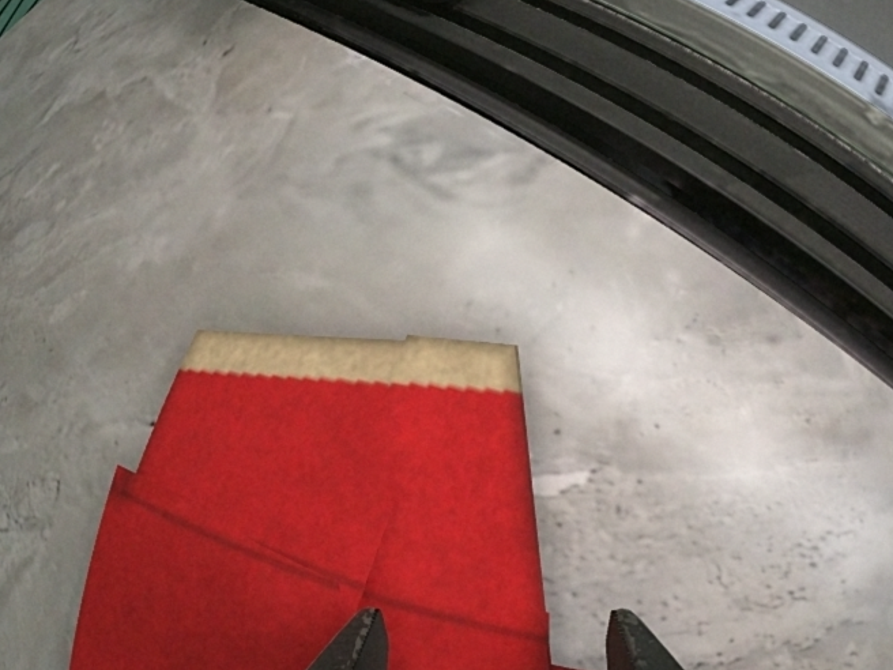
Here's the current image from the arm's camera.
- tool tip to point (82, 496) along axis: 1.5in.
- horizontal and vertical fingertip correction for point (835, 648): Right 3.5in; down 1.5in.
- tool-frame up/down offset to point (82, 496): Down 0.5in.
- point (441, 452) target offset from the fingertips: Left 0.6in; up 0.4in; forward 1.8in.
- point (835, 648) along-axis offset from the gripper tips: 0.4in.
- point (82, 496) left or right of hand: Left.
